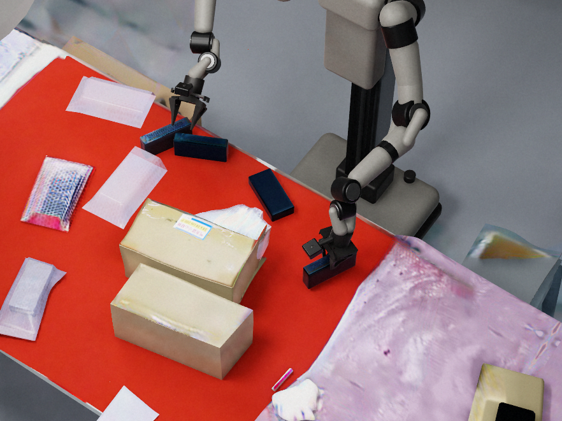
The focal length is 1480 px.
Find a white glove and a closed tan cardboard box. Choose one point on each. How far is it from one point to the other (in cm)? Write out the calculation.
White glove: pixel (296, 402), depth: about 384.3 cm
Closed tan cardboard box: pixel (165, 305), depth: about 382.6 cm
Difference across the image: about 42.3 cm
Depth difference = 384.3 - 382.6 = 1.7 cm
Distance = sqrt(difference across the image^2 + depth difference^2) = sqrt(42.3^2 + 1.7^2) = 42.3 cm
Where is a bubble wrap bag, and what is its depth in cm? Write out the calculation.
Location: (110, 202)
Opposite edges: (102, 218), (151, 153)
Apparent size = sqrt((151 - 102)^2 + (218 - 153)^2) = 81 px
Real size: about 23.9 cm
Depth = focal length * real size / apparent size = 1480 * 23.9 / 81 = 436.7 cm
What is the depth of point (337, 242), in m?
3.94
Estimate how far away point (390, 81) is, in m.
4.54
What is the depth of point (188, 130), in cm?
431.4
